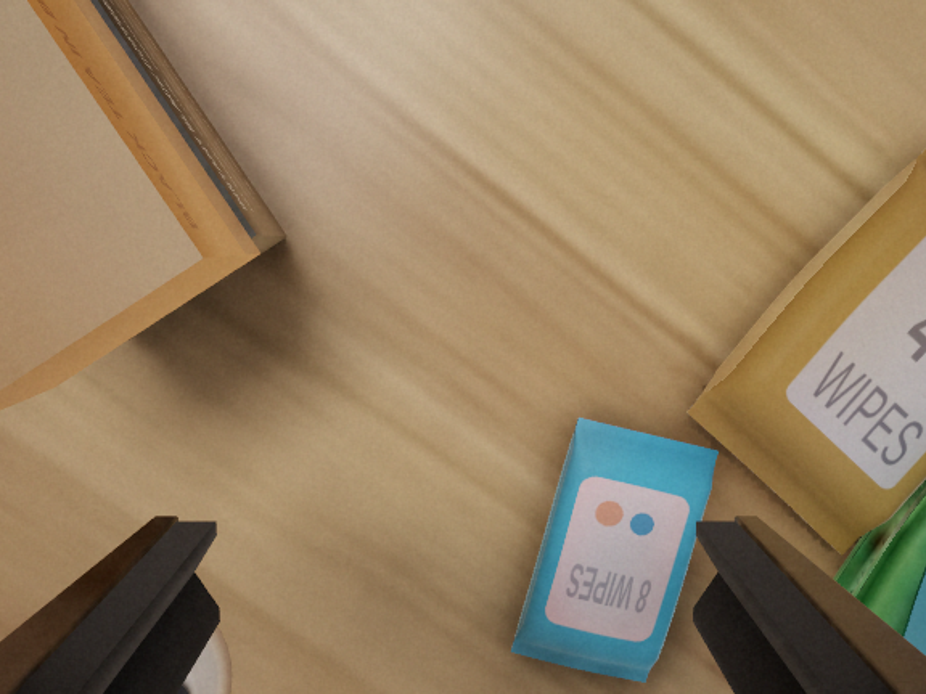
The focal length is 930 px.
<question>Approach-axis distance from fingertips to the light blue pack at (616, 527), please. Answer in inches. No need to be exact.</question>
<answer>Approximately 5in</answer>
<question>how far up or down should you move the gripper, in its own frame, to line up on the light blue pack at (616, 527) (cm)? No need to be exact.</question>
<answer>Down by 4cm</answer>
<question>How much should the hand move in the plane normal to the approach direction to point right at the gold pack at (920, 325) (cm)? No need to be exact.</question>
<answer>Right by 16cm, up by 3cm</answer>
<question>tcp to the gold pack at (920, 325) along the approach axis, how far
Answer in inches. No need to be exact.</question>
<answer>Approximately 5in</answer>
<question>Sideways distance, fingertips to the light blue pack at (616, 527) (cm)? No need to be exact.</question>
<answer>Right by 6cm</answer>
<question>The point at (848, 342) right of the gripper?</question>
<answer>Yes</answer>
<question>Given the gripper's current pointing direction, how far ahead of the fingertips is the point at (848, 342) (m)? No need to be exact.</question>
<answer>Approximately 0.13m</answer>
